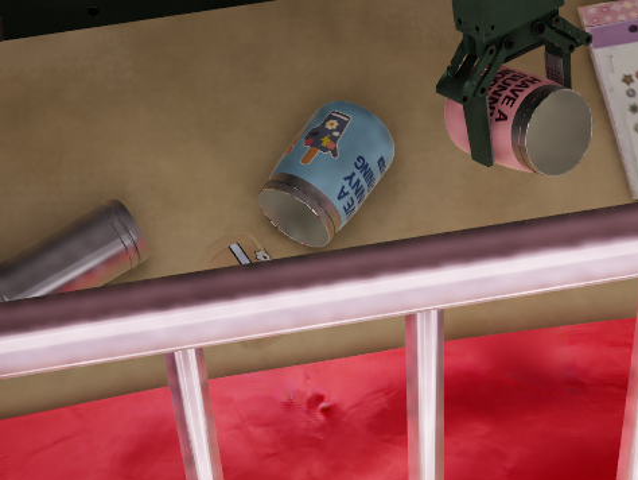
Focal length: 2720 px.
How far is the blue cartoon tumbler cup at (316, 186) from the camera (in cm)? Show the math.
True size ~ 13.7 cm
Opposite edges: (282, 232), (371, 113)
Size in the image = sqrt((371 - 282)**2 + (232 - 113)**2) = 149 px
Depth = focal length * true size / size in the image = 2720 * 13.7 / 149 = 250.1 cm
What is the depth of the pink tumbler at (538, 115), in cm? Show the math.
True size ~ 8.2 cm
Opposite edges: (522, 170), (549, 79)
Size in the image = sqrt((549 - 522)**2 + (170 - 79)**2) = 95 px
Depth = focal length * true size / size in the image = 2720 * 8.2 / 95 = 234.8 cm
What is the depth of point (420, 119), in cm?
255.4
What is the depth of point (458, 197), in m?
2.512
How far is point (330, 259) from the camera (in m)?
1.426
